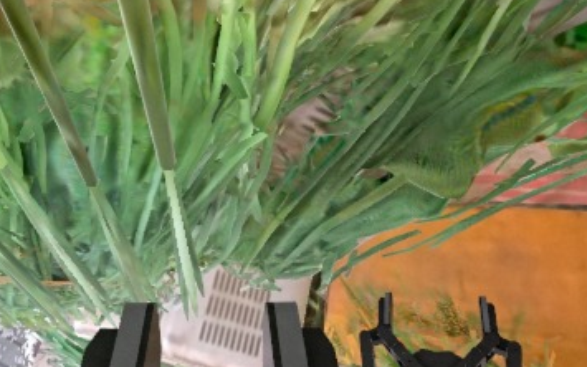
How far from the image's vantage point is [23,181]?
0.728 ft

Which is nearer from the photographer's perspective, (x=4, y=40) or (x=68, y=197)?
(x=4, y=40)

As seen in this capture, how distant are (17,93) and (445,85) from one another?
0.217 metres

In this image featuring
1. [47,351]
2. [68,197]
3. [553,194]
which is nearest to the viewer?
[68,197]

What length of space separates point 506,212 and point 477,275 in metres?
0.132

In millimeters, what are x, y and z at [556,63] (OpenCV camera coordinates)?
(125, -59, 267)

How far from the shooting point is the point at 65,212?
260 millimetres

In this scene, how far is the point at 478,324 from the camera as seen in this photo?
0.903 m

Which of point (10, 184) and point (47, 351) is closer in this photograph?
point (10, 184)

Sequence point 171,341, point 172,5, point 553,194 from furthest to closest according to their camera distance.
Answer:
point 553,194 > point 171,341 > point 172,5

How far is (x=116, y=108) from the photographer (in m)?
0.182

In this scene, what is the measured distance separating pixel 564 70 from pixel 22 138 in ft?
0.819

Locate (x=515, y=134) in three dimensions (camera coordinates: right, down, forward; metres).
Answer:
(0.118, -0.028, 0.299)

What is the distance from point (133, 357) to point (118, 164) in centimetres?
13.1

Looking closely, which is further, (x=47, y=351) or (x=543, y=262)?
(x=47, y=351)

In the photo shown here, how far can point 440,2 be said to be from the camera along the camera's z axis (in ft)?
0.773

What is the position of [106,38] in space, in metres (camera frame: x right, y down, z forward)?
(-0.058, -0.045, 0.153)

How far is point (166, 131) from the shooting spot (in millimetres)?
168

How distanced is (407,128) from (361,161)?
0.123 feet

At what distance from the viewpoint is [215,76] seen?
17.2 cm

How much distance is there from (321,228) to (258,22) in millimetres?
254

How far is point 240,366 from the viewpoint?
35.66 inches

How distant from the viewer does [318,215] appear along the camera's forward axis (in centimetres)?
42.2
